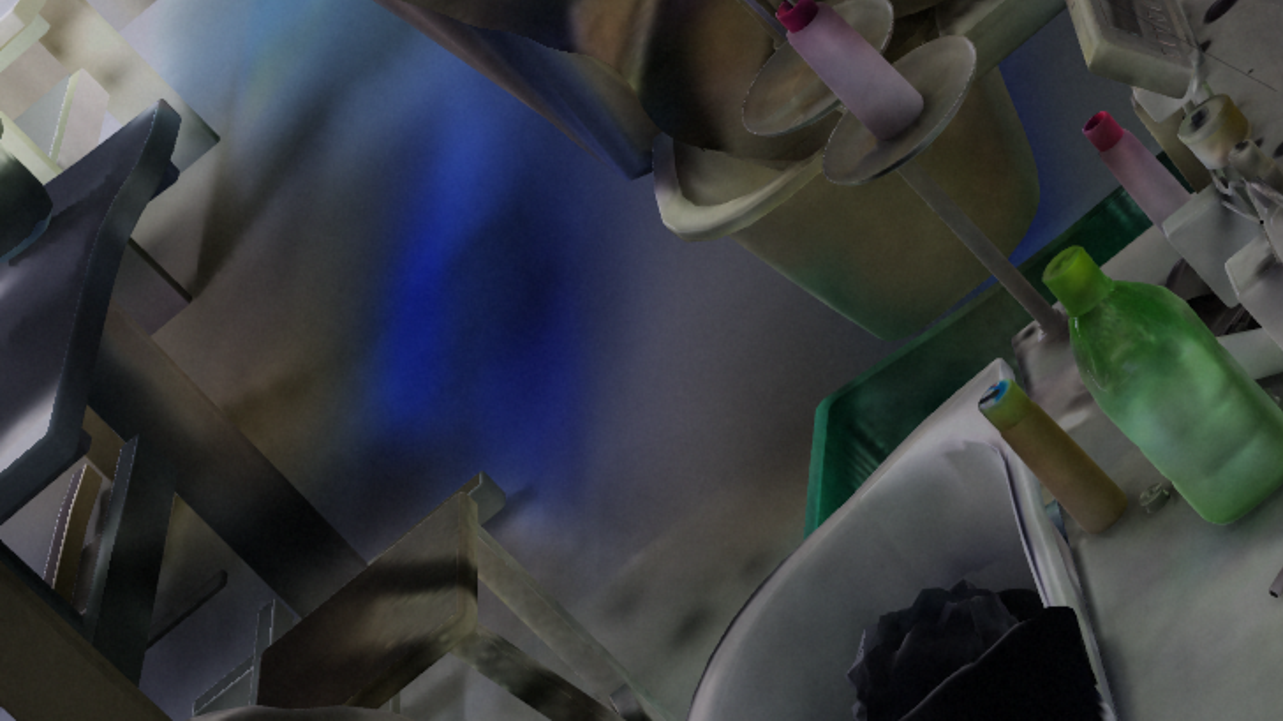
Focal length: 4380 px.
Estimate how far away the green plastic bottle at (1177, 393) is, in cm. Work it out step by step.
Physical size ≈ 17.2 cm
Endpoints: (1098, 303), (1268, 496)
Size in pixels = √((1268 - 1098)² + (496 - 303)²) = 257 px
Distance from the camera = focal length · physical size / size in pixels = 4380 · 17.2 / 257 = 293.1 cm
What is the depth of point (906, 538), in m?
3.329
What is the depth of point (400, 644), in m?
4.559
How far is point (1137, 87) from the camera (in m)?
2.852
